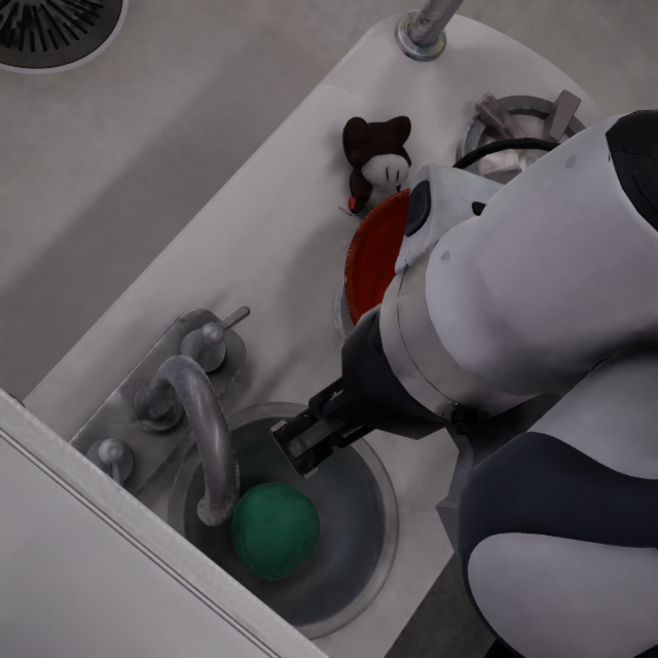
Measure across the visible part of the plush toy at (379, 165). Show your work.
True size ≈ 4.6 cm
Edge pixels: (350, 165), (409, 167)
Size in the image = √((409 − 350)² + (167 − 165)²) = 59 px
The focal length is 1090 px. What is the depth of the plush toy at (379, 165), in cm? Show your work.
Depth = focal length × true size ÷ size in the image = 1090 × 4.6 ÷ 59 = 85.0 cm
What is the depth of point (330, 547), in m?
0.81
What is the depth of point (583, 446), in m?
0.39
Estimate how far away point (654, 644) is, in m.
0.37
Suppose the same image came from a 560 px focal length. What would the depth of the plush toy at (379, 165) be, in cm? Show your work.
Depth = focal length × true size ÷ size in the image = 560 × 4.6 ÷ 59 = 43.7 cm
